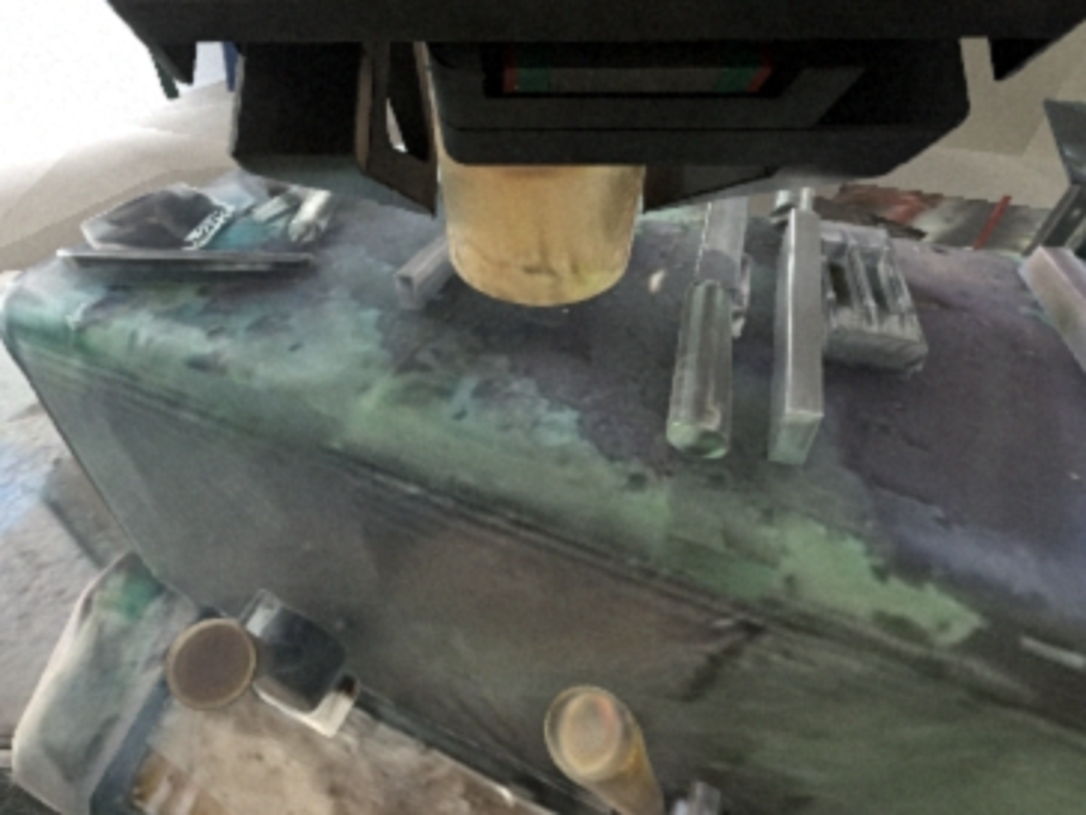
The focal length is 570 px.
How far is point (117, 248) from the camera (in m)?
0.212
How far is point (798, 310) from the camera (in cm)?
15.6
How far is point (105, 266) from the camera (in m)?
0.208
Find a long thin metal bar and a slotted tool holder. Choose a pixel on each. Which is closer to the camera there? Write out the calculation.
Long thin metal bar: at (147, 260), depth: about 20.6 cm
Slotted tool holder: at (885, 340), depth: about 15.1 cm
Comparison: 15.1 < 20.6
Closer to the camera: slotted tool holder
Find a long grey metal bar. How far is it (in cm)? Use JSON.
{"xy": [703, 349], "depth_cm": 14.6}
